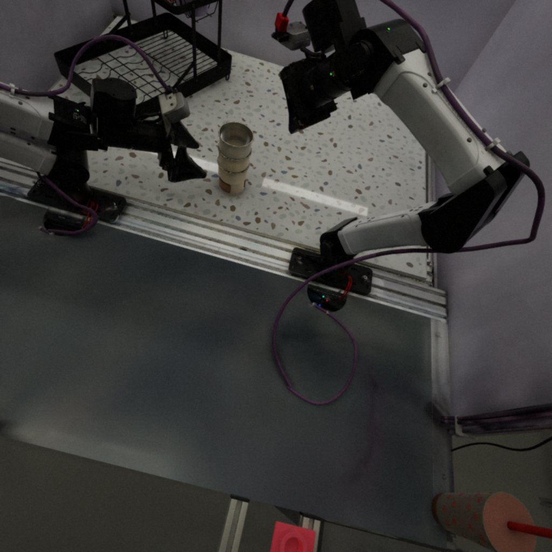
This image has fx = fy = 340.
**Question:** For my depth test, please say which of the black dish rack located at [188, 89] and the thin red rod located at [539, 533] is the farther object.
**Answer:** the black dish rack

**Question:** Is it point [68, 107] or point [488, 168] that's farther from the camera?
**Answer:** point [68, 107]

**Question:** Please report the distance between the lens and point [448, 9]. Answer in inches.
**Answer:** around 37.9 inches

